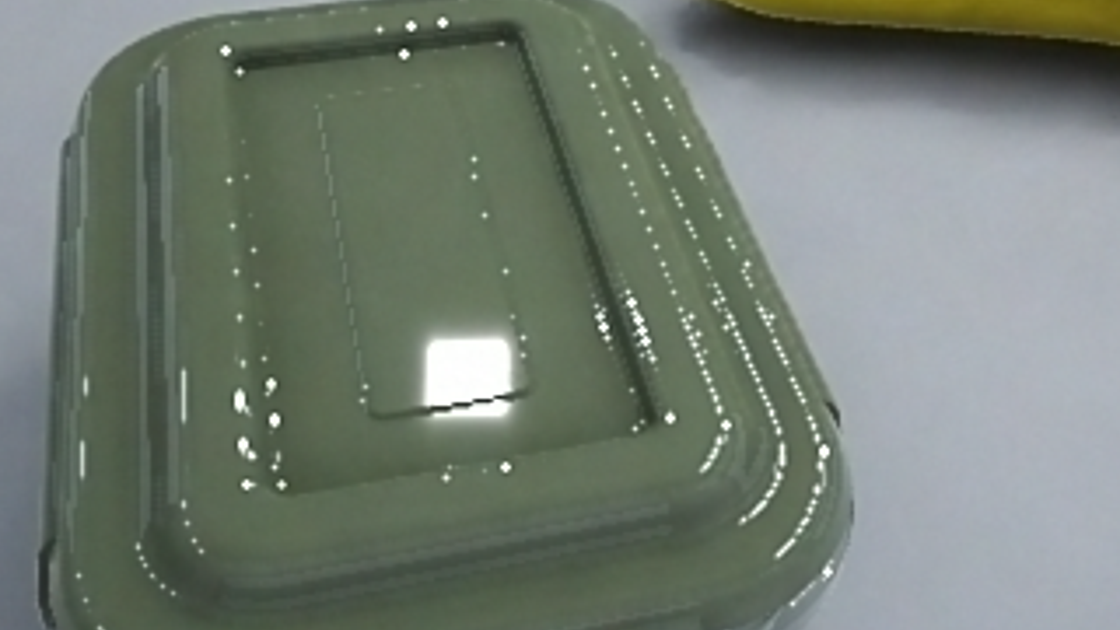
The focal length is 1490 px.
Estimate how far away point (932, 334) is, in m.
0.29
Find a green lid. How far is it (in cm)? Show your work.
Position in the image: (495, 421)
Endpoints: (42, 449), (818, 362)
Span in the image = √((818 − 42)² + (449 − 362)²) = 781 px
True span ≈ 10.4 cm
Depth = focal length × true span ÷ span in the image = 1490 × 10.4 ÷ 781 = 19.8 cm
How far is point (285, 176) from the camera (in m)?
0.23
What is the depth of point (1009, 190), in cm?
32.6
